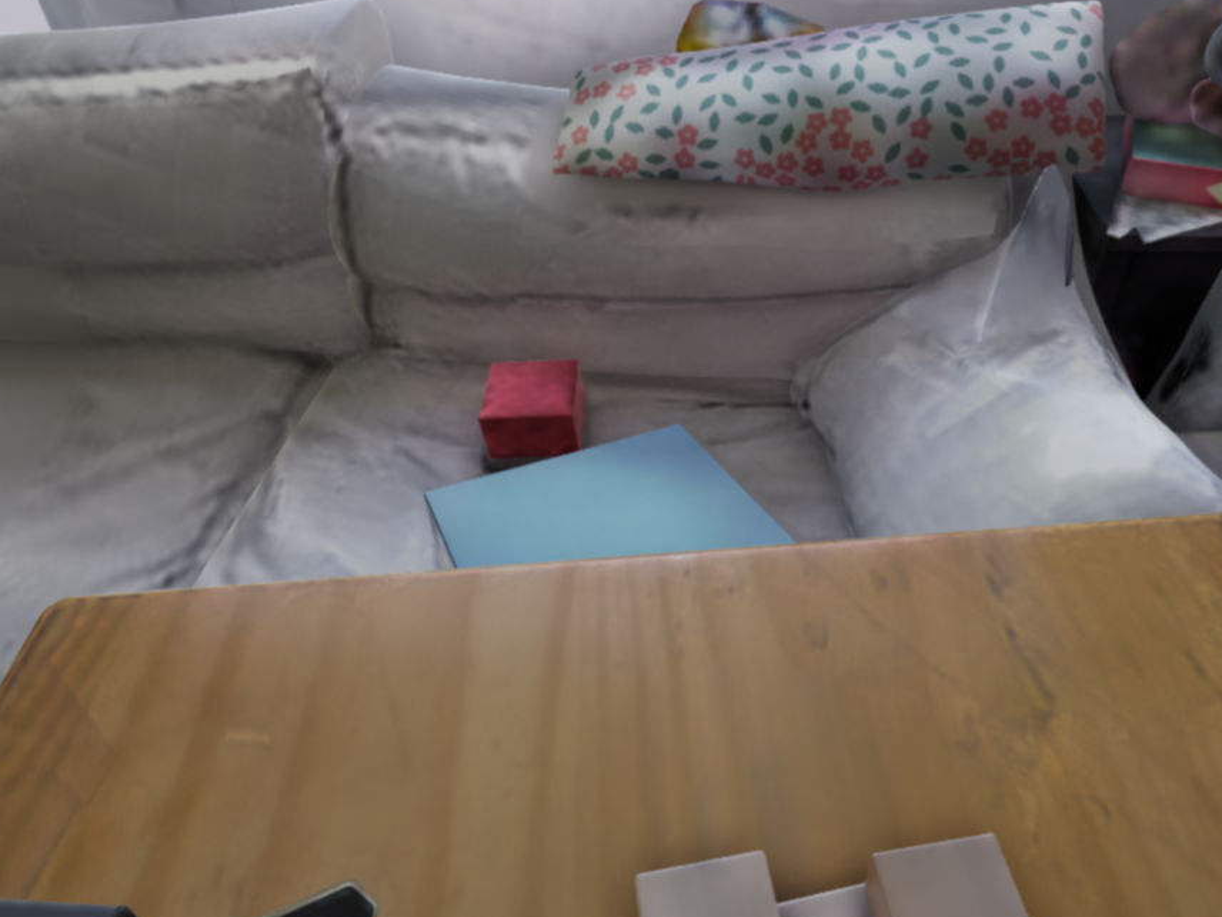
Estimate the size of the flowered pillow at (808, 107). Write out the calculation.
True size ≈ 69.4 cm
Edge pixels: (562, 126), (1104, 85)
Size in pixels = sqrt((1104 - 562)^2 + (126 - 85)^2) = 544 px
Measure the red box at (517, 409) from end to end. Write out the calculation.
True size ≈ 14.1 cm
Edge pixels: (481, 411), (585, 406)
Size in pixels = sqrt((585 - 481)^2 + (411 - 406)^2) = 104 px
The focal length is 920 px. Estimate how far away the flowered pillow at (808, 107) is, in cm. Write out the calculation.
Depth = focal length * true size / size in pixels = 920 * 69.4 / 544 = 117.4 cm
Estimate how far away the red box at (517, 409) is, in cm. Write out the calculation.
Depth = focal length * true size / size in pixels = 920 * 14.1 / 104 = 124.7 cm
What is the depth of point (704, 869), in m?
0.17
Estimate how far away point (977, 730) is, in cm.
22.5
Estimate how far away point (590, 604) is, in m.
0.25
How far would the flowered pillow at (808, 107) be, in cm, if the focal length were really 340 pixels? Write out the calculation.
Depth = focal length * true size / size in pixels = 340 * 69.4 / 544 = 43.4 cm
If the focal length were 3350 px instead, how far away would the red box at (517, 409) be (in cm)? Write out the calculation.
Depth = focal length * true size / size in pixels = 3350 * 14.1 / 104 = 454.2 cm
